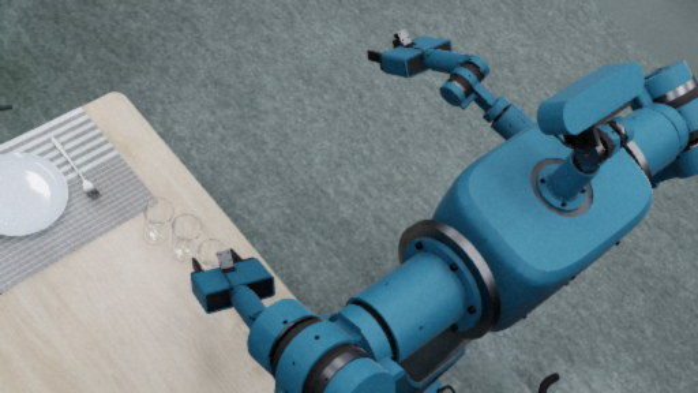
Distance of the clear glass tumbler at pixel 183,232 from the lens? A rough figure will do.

approximately 1.8 metres

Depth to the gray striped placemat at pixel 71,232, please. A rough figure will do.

approximately 1.8 metres

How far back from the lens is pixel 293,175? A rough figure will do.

approximately 2.7 metres

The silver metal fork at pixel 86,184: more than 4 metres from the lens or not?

no

